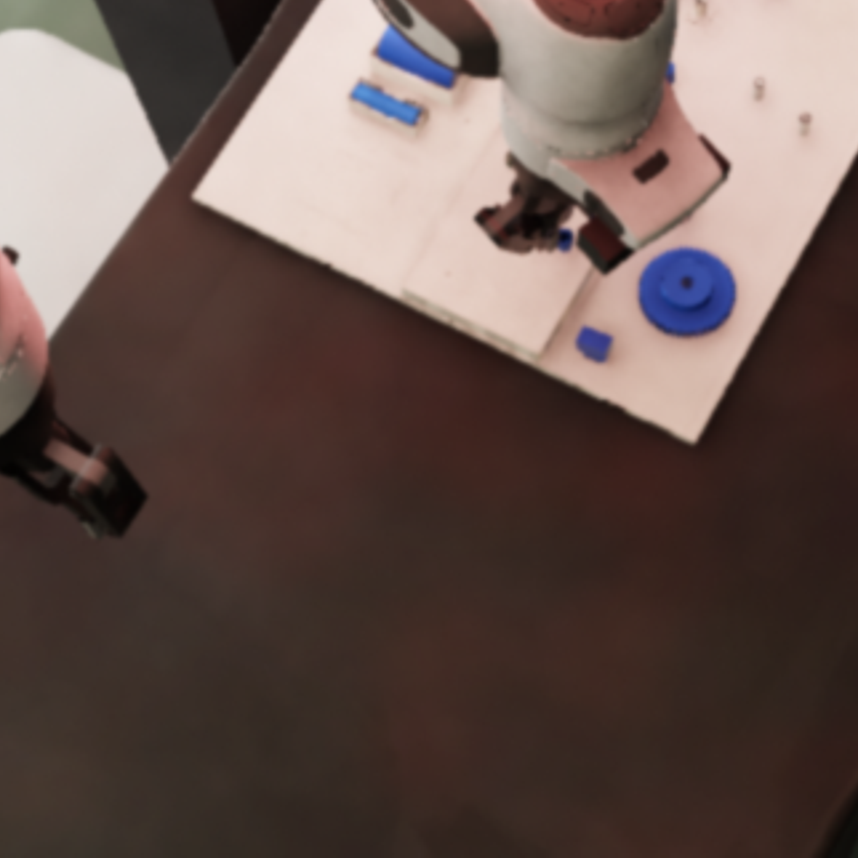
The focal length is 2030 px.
Can the hand, opened 0.1 m, get around the large blue gear @ (686, 283)? Yes or no?
=> Yes.
